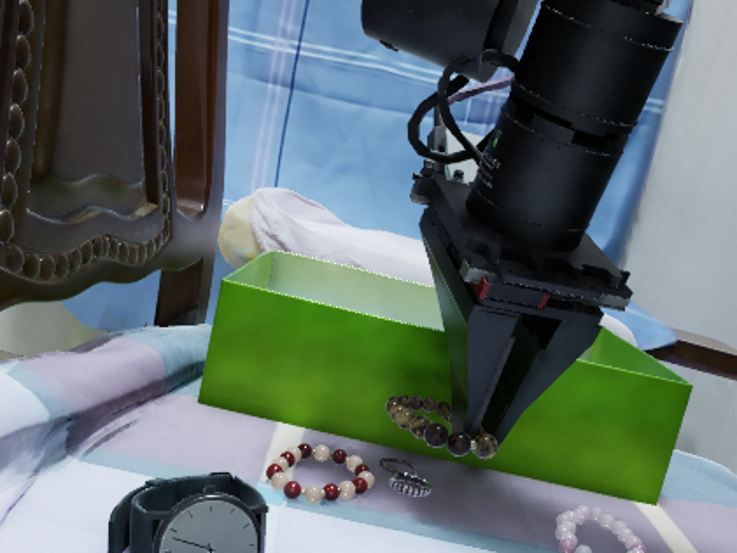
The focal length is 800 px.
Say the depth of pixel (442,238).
0.396 m or so.

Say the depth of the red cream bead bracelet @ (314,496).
Depth: 0.355 m.

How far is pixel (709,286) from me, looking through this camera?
Depth: 1.395 m.

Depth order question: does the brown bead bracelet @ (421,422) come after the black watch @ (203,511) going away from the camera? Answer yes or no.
yes

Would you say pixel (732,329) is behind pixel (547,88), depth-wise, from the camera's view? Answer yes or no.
yes

